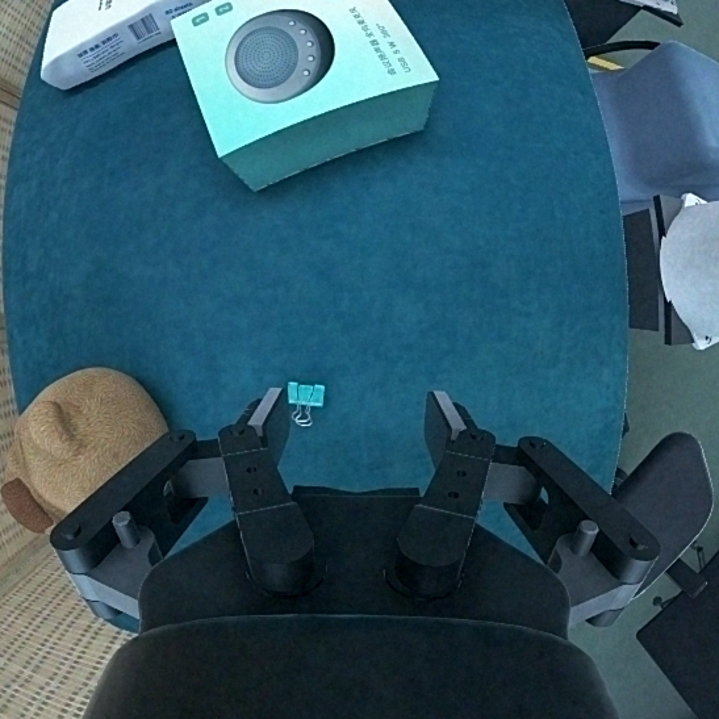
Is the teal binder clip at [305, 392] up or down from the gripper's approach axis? down
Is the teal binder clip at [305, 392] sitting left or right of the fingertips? left
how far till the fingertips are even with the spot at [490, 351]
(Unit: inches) roughly 6.9 inches
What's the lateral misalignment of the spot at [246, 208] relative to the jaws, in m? 0.100 meters to the left
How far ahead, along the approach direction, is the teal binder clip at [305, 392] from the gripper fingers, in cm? roughly 15.9 centimeters
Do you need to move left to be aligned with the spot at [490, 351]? no
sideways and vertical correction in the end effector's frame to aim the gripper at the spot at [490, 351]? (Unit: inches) 4.7 inches to the right, 0.9 inches down
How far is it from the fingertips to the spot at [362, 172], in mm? roughly 239 millimeters
